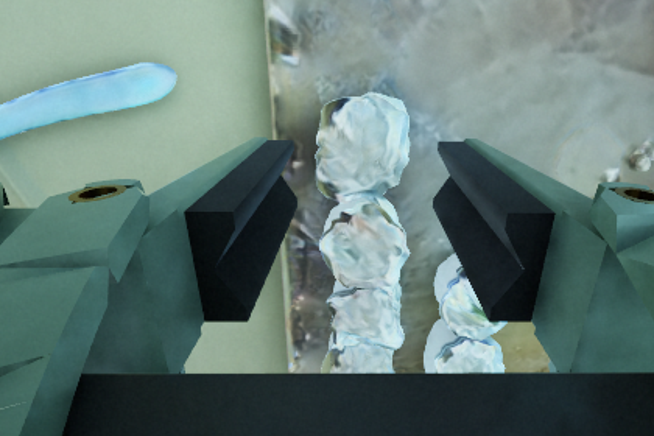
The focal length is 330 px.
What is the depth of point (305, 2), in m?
0.120
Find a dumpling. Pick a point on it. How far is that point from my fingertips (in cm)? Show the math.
Where the fingertips would meet: pixel (365, 173), depth ≈ 10.3 cm
Dumpling: pixel (360, 151), depth ≈ 11.6 cm
Ahead = object depth - fingertip depth = 11.6 - 10.3 = 1.3 cm
Right of the fingertips ≈ -0.2 cm
Down from the fingertips ≈ -0.8 cm
Distance = sqrt(ahead^2 + right^2 + down^2) = sqrt(1.3^2 + (-0.2)^2 + (-0.8)^2) = 1.5 cm
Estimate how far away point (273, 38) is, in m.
0.123
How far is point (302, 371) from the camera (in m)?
0.170
